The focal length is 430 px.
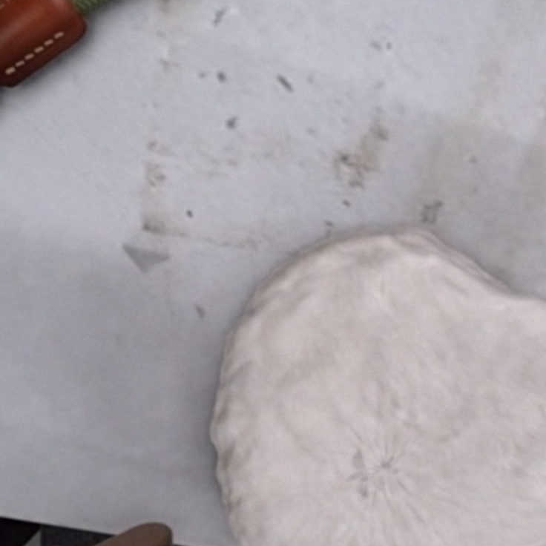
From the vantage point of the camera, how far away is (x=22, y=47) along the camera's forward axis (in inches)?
5.35

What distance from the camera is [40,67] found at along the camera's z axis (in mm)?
139

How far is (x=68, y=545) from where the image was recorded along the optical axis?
0.43 metres

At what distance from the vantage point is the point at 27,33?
0.14 meters

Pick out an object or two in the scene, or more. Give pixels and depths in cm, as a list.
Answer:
- white furry round pouch (471, 419): 12.8 cm
- keychain (37, 13): 13.3 cm

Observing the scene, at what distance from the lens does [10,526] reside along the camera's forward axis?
1.445 feet

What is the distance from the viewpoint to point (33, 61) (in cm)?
13.8

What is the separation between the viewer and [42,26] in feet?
0.44
